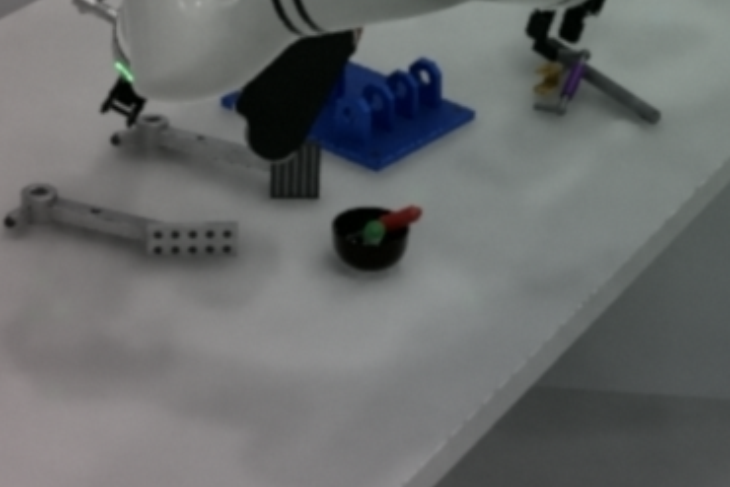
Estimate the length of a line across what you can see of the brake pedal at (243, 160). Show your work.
Actual size ≈ 15.3 cm
Edges: (110, 140), (319, 172)
Apparent size = √((319 − 110)² + (172 − 140)²) = 211 px
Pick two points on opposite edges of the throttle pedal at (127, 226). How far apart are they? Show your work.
Actual size ≈ 14.8 cm
Edges: (19, 205), (238, 248)
Apparent size = √((238 − 19)² + (248 − 205)²) = 223 px
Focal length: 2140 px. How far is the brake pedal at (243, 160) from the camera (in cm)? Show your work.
Distance from the camera = focal length × actual size / apparent size = 2140 × 15.3 / 211 = 155.2 cm
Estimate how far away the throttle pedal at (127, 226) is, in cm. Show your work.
Distance from the camera = focal length × actual size / apparent size = 2140 × 14.8 / 223 = 142.0 cm
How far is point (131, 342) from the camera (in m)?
1.296
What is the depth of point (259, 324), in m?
1.325
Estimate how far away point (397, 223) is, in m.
1.386
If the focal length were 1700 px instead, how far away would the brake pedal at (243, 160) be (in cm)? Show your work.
Distance from the camera = focal length × actual size / apparent size = 1700 × 15.3 / 211 = 123.3 cm
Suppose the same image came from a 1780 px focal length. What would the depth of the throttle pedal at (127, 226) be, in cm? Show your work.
Distance from the camera = focal length × actual size / apparent size = 1780 × 14.8 / 223 = 118.1 cm
